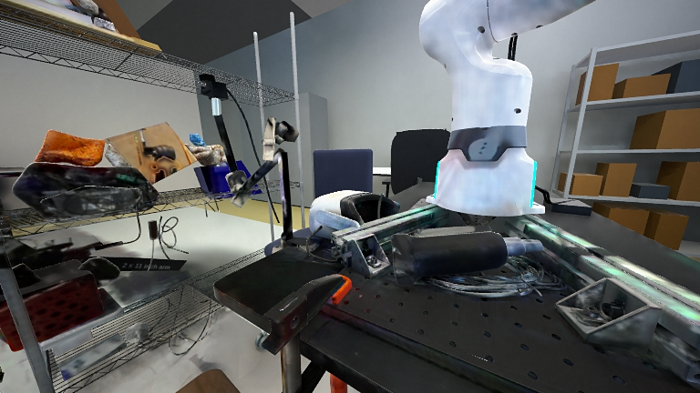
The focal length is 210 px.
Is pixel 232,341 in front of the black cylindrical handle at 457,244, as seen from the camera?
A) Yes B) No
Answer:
B
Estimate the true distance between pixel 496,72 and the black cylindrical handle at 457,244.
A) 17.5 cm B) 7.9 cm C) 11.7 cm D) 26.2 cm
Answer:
D
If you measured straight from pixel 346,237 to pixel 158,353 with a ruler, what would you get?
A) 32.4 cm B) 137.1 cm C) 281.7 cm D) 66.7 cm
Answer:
B
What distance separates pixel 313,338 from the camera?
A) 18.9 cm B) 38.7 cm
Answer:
A
